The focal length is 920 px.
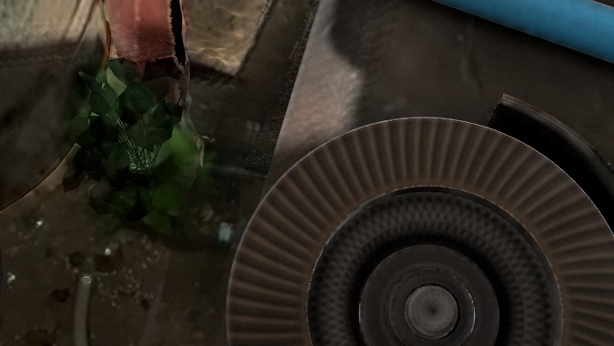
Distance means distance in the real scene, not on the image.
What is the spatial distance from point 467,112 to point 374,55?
0.044m

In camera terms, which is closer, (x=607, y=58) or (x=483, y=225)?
(x=483, y=225)

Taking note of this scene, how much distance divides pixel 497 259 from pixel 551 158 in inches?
1.69

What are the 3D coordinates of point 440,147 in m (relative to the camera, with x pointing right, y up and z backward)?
(0.038, 0.007, -0.264)

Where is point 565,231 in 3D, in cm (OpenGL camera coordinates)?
(7.2, -1.6, -25.7)

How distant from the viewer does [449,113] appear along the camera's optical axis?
0.366 metres

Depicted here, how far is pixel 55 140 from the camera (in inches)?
41.40

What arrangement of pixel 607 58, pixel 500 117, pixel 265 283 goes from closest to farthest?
pixel 265 283 < pixel 500 117 < pixel 607 58

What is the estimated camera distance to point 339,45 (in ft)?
1.224

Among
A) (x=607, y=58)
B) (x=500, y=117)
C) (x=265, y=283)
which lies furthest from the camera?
(x=607, y=58)

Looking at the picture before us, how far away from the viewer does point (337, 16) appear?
0.376 metres

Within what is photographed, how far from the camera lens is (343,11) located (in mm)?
377

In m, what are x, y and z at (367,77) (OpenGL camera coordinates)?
(0.024, 0.038, -0.370)

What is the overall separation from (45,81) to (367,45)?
61.1cm

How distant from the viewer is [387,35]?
1.229ft

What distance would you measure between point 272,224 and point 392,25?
14.6cm

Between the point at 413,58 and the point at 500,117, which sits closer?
the point at 500,117

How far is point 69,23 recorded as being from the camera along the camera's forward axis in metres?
0.913

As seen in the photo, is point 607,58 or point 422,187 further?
point 607,58

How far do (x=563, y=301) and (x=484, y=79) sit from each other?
140 mm

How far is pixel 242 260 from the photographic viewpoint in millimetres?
257

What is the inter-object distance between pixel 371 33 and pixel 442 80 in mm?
35

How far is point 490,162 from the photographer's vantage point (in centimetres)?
26.2
